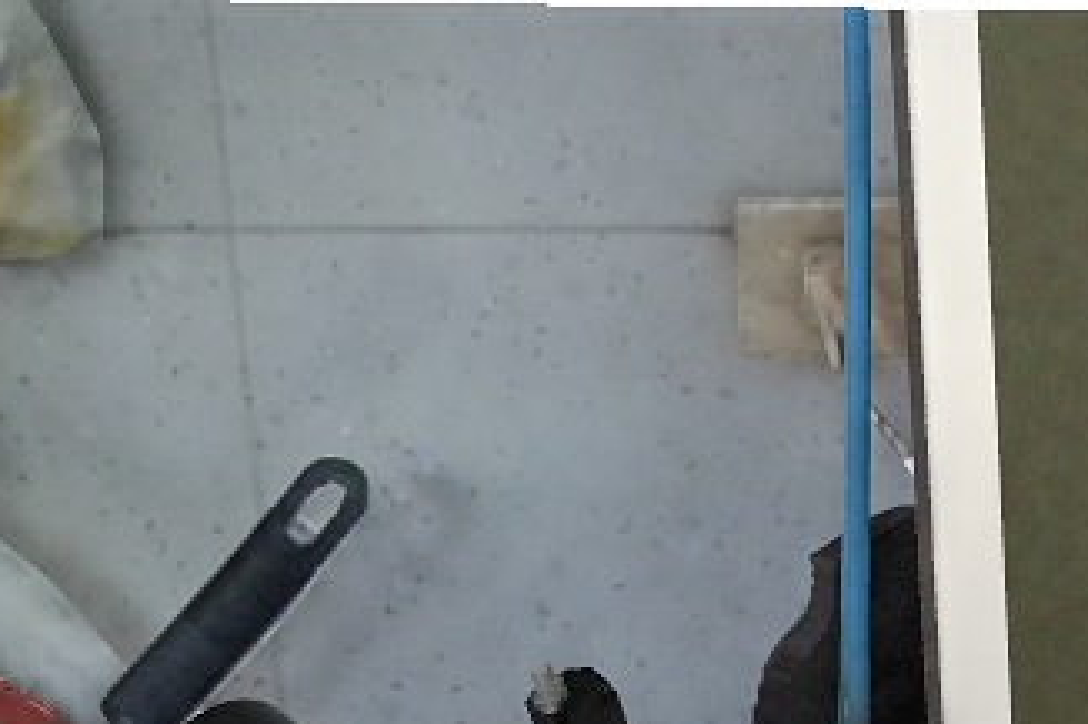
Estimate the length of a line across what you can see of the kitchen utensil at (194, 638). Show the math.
Real size ≈ 3.2 cm
Edges: (173, 620), (234, 673)
Apparent size = sqrt((234 - 173)^2 + (673 - 620)^2) = 81 px
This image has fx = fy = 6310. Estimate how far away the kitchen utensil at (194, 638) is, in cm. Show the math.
Distance from the camera = focal length * real size / apparent size = 6310 * 3.2 / 81 = 249.3 cm
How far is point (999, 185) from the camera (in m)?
1.60
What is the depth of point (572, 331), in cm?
255.7
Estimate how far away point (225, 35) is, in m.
2.51
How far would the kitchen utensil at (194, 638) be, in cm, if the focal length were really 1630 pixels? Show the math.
Distance from the camera = focal length * real size / apparent size = 1630 * 3.2 / 81 = 64.4 cm
